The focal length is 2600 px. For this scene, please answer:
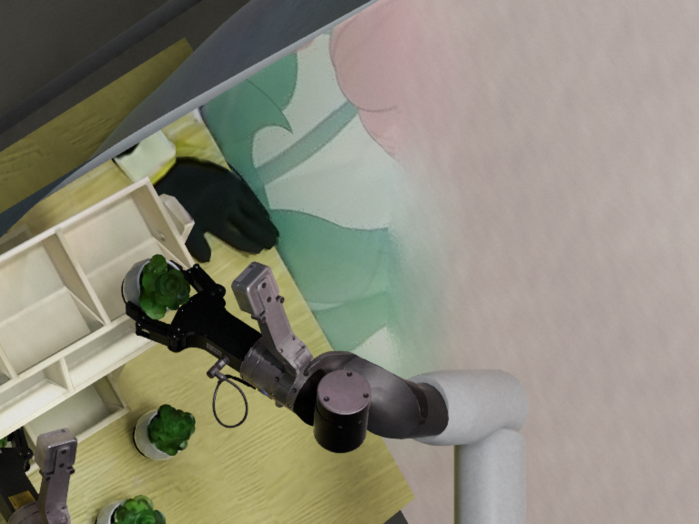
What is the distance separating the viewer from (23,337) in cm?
287.9

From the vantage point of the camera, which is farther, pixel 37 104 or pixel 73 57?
pixel 73 57

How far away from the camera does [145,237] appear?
2980 mm

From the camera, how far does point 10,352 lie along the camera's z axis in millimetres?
2867

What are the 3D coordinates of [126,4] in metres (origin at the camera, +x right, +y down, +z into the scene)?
(-0.365, -0.423, 4.265)

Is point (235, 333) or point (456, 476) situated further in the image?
point (456, 476)

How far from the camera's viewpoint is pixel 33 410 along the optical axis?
9.850ft

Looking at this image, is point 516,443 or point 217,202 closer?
point 516,443

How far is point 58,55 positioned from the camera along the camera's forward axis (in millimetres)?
4183

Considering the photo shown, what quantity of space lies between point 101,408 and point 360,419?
1.949ft

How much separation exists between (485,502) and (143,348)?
44.9cm

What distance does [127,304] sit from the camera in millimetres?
2849

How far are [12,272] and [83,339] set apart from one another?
4.40 inches

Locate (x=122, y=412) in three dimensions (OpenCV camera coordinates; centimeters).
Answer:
(-28.1, 18.7, 322.2)

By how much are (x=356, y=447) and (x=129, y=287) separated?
30.6 cm

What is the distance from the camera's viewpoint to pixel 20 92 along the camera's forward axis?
4.13 m

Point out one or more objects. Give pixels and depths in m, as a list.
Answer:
- green succulent [157, 280]: 2.826 m

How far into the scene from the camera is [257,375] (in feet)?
9.18
